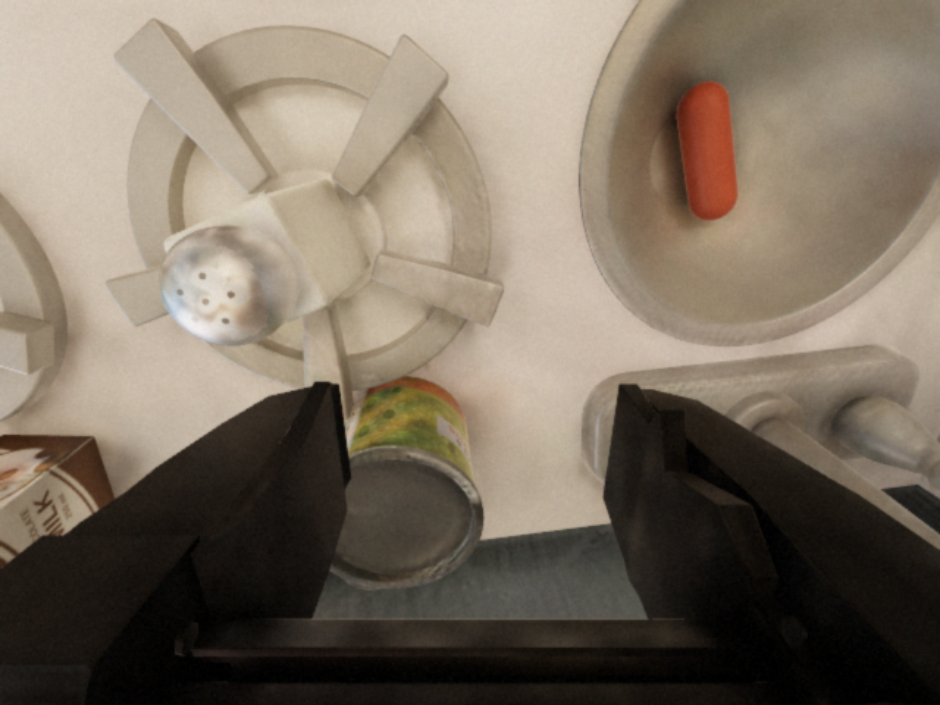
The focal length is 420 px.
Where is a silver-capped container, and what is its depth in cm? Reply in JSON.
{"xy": [243, 253], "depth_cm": 8.4}
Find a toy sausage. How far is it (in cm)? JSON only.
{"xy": [701, 106], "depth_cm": 18.9}
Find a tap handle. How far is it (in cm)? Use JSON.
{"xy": [881, 428], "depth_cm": 18.3}
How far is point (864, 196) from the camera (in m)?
0.20
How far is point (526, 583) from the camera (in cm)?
21.1
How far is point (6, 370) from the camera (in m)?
0.17
